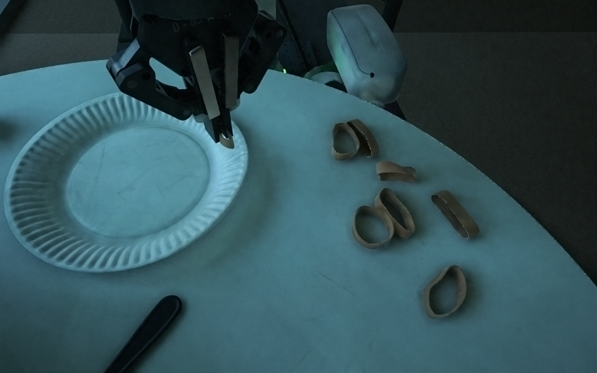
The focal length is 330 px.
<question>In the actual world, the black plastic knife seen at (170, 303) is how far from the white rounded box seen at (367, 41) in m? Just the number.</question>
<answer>0.421</answer>
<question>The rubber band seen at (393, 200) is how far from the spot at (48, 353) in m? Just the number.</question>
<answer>0.322</answer>
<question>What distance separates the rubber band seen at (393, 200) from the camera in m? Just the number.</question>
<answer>0.344</answer>
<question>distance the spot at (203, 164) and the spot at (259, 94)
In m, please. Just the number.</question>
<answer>0.130</answer>
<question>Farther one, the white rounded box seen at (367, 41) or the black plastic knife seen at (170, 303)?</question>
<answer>white rounded box</answer>
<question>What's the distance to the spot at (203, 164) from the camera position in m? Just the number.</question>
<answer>0.356</answer>
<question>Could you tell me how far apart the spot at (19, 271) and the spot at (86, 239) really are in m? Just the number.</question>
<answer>0.056</answer>
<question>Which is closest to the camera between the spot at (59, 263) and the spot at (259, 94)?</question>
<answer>spot at (59, 263)</answer>
